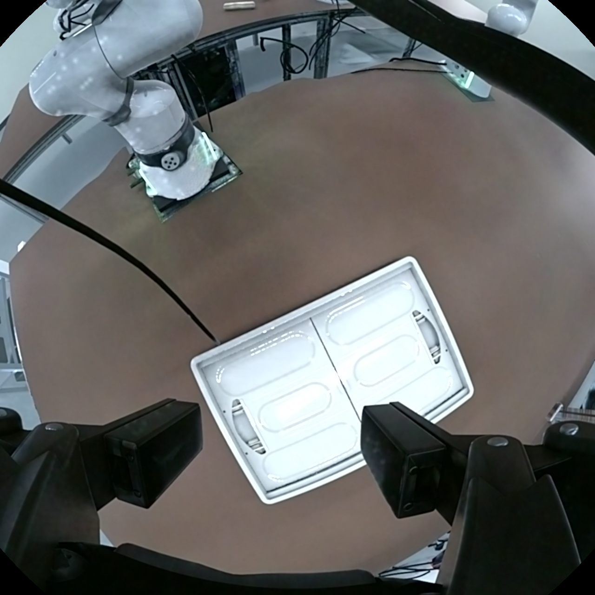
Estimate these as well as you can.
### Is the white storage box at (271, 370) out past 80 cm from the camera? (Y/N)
N

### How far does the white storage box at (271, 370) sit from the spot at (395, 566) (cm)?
A string stretched from the spot at (395, 566) to the white storage box at (271, 370) would measure 57.2 cm.

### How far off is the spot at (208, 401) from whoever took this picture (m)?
From the viewpoint of this photo, the spot at (208, 401) is 0.388 m away.

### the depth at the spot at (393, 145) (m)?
The camera sees the spot at (393, 145) at a depth of 0.541 m.

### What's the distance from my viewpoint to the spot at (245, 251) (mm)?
In camera coordinates, the spot at (245, 251) has a depth of 488 mm.

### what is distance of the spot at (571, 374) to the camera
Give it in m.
The spot at (571, 374) has a depth from the camera of 0.441 m.

